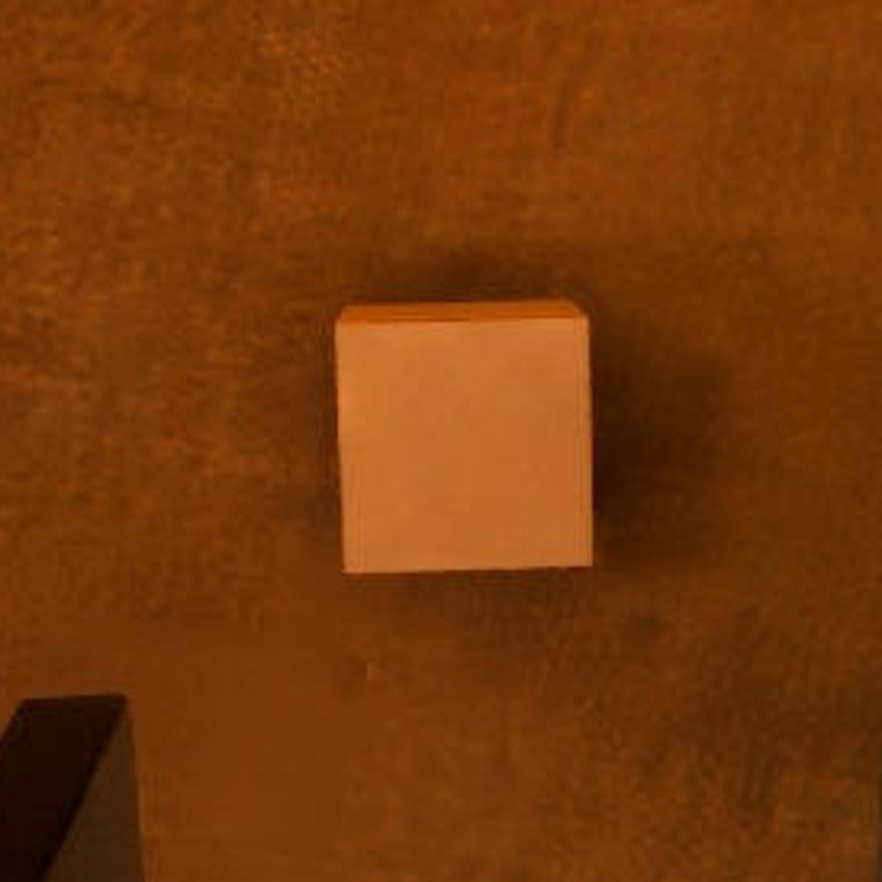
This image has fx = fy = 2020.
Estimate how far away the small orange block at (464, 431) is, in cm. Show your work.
True span: about 2.9 cm
Opposite edges: (460, 303), (469, 569)
Span in pixels = sqrt((469 - 460)^2 + (569 - 303)^2) = 266 px
Distance from the camera = focal length * true span / span in pixels = 2020 * 2.9 / 266 = 22.0 cm
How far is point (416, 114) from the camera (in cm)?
22.2
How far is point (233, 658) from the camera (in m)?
0.23
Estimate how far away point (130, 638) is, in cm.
23.1
